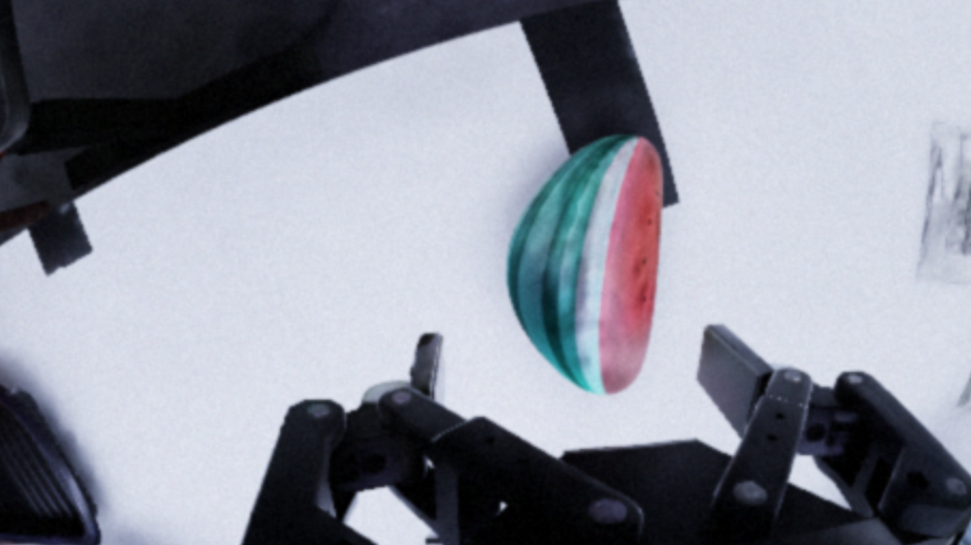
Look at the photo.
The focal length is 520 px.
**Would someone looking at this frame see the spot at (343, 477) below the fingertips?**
yes

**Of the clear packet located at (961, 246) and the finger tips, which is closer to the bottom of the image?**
the finger tips

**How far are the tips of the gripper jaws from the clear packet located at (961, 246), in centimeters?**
35.6 cm

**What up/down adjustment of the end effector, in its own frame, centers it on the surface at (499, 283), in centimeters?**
1.0 cm down

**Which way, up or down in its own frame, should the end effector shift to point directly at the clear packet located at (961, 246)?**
up

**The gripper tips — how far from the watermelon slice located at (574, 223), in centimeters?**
5.4 cm

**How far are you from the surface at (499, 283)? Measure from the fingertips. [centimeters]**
9.6 cm

